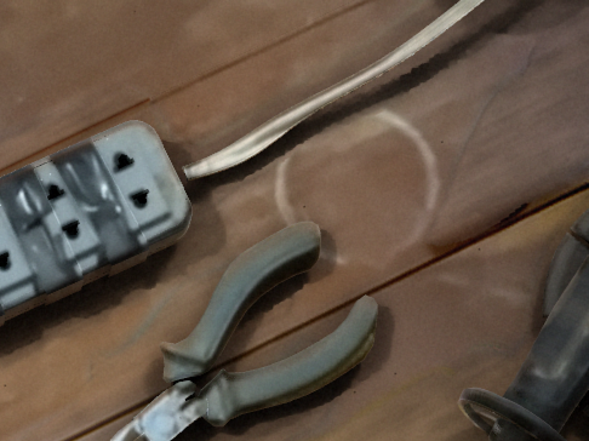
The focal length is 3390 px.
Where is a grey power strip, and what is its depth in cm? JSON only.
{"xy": [75, 205], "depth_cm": 133.4}
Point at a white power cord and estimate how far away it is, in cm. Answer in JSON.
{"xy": [250, 145], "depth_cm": 136.0}
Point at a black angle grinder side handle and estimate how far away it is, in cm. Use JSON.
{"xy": [543, 410], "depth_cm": 132.0}
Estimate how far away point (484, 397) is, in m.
1.314
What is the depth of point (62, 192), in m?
1.341
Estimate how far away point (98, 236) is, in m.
1.332
